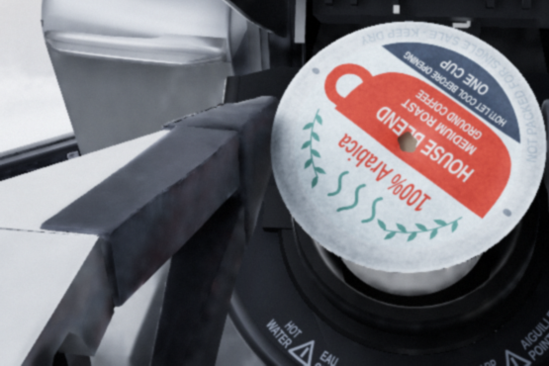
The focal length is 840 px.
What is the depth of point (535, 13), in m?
0.235
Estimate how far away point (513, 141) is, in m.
0.153
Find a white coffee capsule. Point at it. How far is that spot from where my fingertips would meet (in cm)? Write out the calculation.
Where the fingertips would meet: pixel (408, 108), depth ~ 16.4 cm
White coffee capsule: pixel (375, 179), depth ~ 15.1 cm
Forward = object depth - fingertip depth = 15.1 - 16.4 = -1.3 cm
Right of the fingertips ~ -0.6 cm
Down from the fingertips ~ 1.3 cm
Straight-line distance = sqrt(forward**2 + right**2 + down**2) = sqrt((-1.3)**2 + (-0.6)**2 + 1.3**2) = 1.9 cm
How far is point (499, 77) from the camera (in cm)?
15.8
